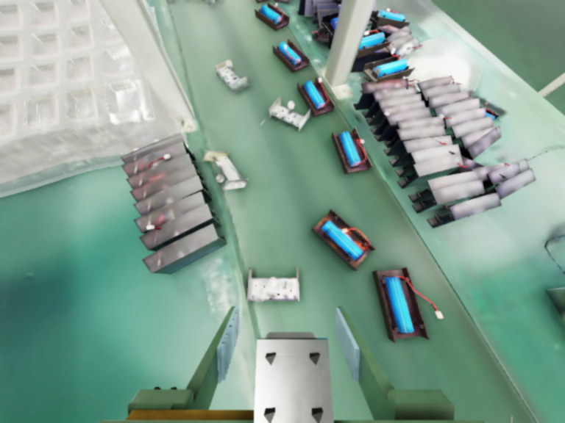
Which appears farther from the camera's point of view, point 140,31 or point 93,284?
point 93,284

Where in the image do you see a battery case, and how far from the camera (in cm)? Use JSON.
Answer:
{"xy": [395, 309], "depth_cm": 25.0}

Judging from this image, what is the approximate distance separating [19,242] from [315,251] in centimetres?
44.3

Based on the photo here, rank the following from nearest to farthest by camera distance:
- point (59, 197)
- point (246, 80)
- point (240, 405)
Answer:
1. point (240, 405)
2. point (59, 197)
3. point (246, 80)

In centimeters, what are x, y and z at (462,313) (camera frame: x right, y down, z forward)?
(24.9, 14.1, 26.3)

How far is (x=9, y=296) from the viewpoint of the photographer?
0.843 ft

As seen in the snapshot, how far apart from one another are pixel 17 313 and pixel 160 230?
0.222 metres

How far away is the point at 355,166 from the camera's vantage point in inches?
13.06

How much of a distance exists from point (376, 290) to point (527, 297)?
219mm

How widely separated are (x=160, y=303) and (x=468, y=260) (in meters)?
0.448

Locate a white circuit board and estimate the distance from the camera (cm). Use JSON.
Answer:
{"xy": [271, 285], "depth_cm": 24.5}

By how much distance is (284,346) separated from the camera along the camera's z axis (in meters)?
0.071

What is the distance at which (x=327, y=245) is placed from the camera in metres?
0.295

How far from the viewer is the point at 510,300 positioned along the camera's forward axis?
0.888 ft

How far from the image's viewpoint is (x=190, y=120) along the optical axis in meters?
0.357

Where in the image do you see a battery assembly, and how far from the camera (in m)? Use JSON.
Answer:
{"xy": [395, 70], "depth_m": 0.362}

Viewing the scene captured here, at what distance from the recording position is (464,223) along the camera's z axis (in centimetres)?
31.2

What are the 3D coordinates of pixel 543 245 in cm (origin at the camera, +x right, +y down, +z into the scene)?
(42.2, 5.5, 30.7)

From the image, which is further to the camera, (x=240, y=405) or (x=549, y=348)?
(x=549, y=348)

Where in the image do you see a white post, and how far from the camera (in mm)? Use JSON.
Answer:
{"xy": [130, 12], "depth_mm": 217}

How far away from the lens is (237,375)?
0.225m
